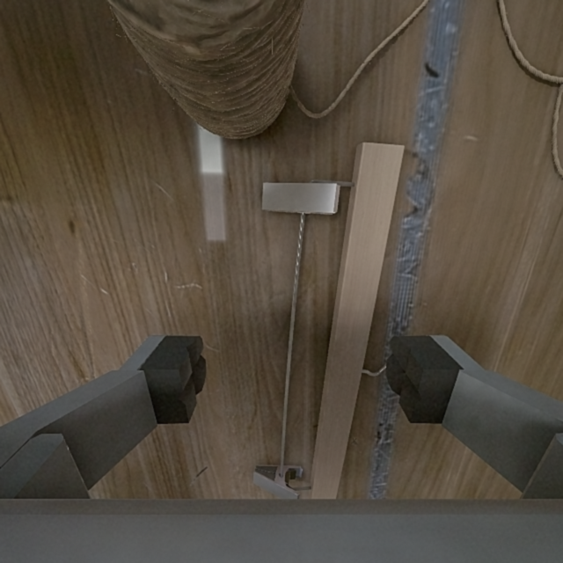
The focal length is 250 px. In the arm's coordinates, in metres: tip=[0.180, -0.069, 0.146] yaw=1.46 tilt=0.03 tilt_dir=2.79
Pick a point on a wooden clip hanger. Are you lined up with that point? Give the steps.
Wooden clip hanger: pixel (370, 208)
Spot straight below the gripper: (286, 259)
Error right in the image ≈ 0.057 m
Error up in the image ≈ 0.038 m
Image right, in the arm's axes = (cos(yaw), sin(yaw)) = (cos(1.46), sin(1.46)) = (0.111, 0.994)
Image up, in the arm's axes = (-sin(yaw), cos(yaw)) = (-0.994, 0.111)
Move = error right × image right + error up × image up = 0.057 × (0.111, 0.994) + 0.038 × (-0.994, 0.111) = (-0.031, 0.061) m
New position = tip + move = (0.180, -0.069) + (-0.031, 0.061) = (0.149, -0.008) m
Length of the move = √((-0.031)² + 0.061²) = 0.068 m
Lined up (within 0.02 m)? 0.068 ≥ 0.02, so no
